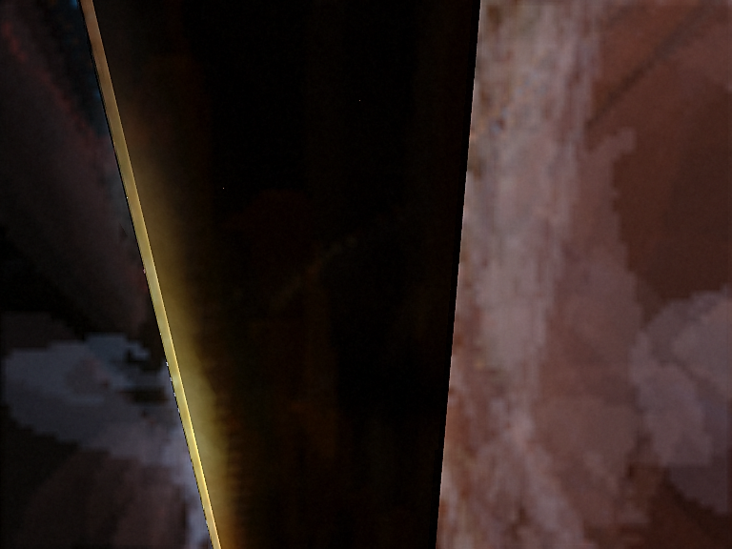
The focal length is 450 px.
1. Could you estimate how far the point at column 10, row 457 is from the camera? Answer in a sentence.
In this image, the depth of the point at column 10, row 457 is roughly 37.2 cm.
2. Find the depth of the point at column 93, row 314. Answer in a sentence.
Looking through the camera, the point at column 93, row 314 is about 52.1 cm away.
3. does the point at column 30, row 441 sit closer to the lens than the point at column 691, row 457 does
Answer yes or no.
No
4. Given the point at column 91, row 335 and the point at column 622, row 473, return the one closer to the camera. Answer in a sentence.
Comparing how far the point at column 91, row 335 and the point at column 622, row 473 are from the camera, the nearer is the point at column 622, row 473.
5. What depth does the camera see the point at column 623, row 296 at? Answer in a sentence.
Looking through the camera, the point at column 623, row 296 is about 35.2 cm away.
